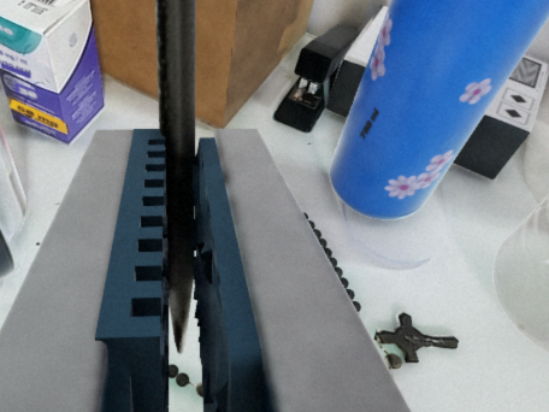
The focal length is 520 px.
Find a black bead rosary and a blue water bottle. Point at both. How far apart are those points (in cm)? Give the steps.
Black bead rosary: pixel (411, 337), depth ≈ 30.2 cm
Blue water bottle: pixel (470, 7), depth ≈ 22.6 cm
Difference in the image plane ≈ 15.8 cm
Depth difference = 30.2 − 22.6 = 7.6 cm
Distance = √(difference in the image plane² + depth difference²) = √(15.8² + 7.6²) = 17.5 cm
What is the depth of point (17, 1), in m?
0.32
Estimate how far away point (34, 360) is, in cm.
3.0
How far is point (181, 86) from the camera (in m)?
0.06
